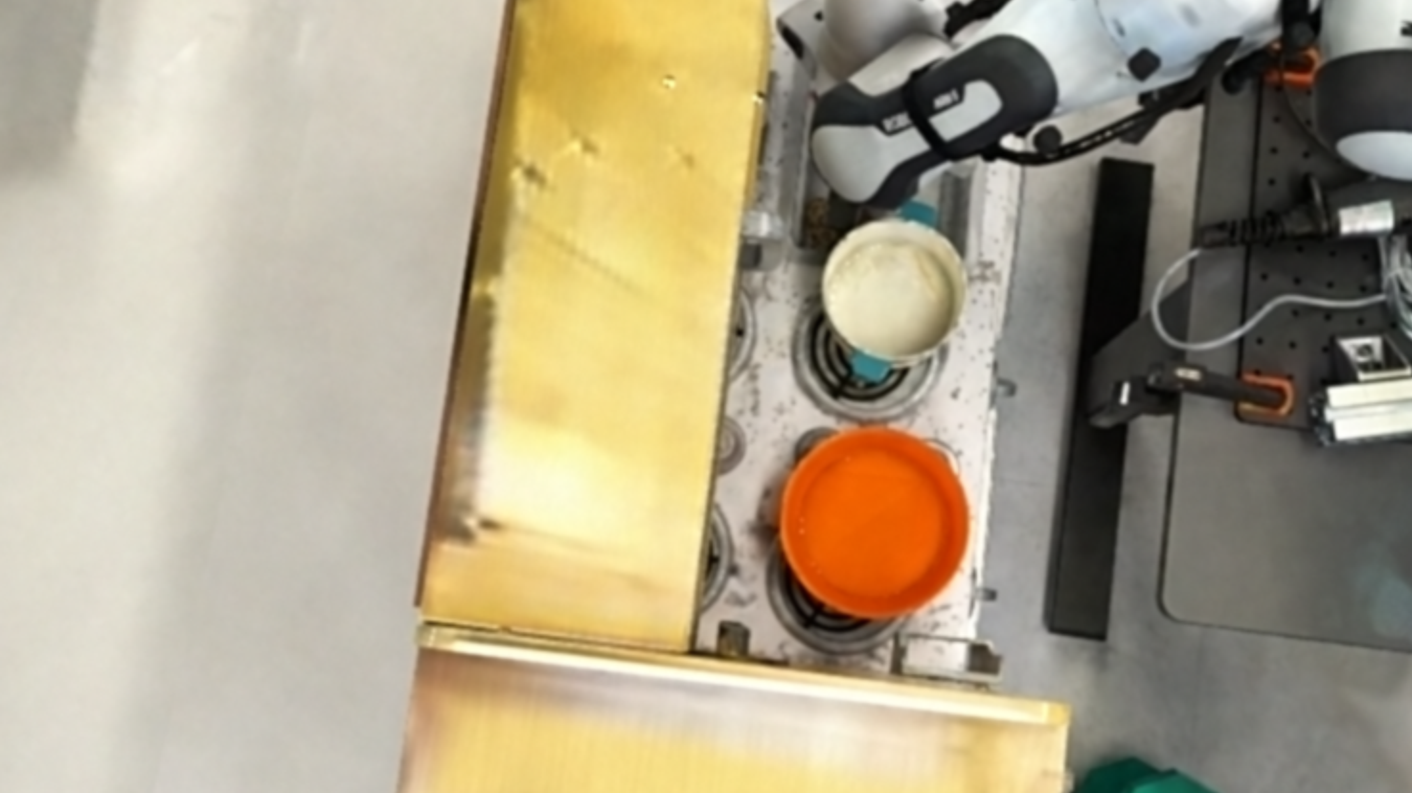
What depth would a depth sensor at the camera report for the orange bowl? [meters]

Approximately 1.34 meters

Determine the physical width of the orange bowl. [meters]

Approximately 0.16 meters

